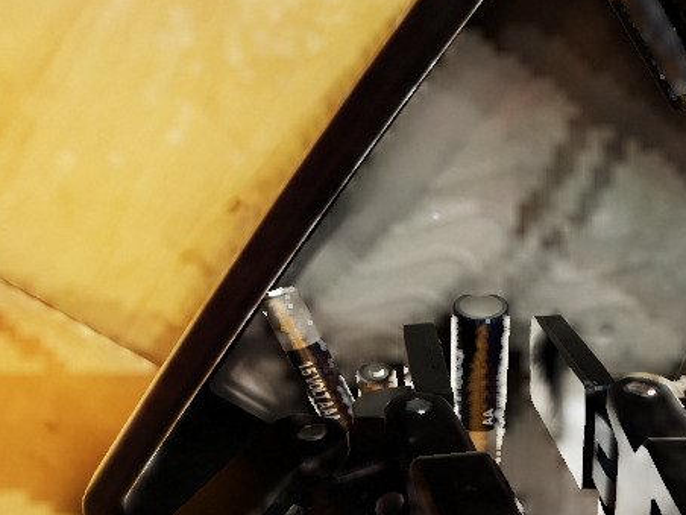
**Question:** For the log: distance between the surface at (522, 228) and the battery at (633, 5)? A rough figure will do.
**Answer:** 5 cm

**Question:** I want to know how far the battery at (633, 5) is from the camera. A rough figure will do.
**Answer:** 14 cm

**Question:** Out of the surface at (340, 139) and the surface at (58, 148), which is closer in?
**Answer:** The surface at (340, 139)

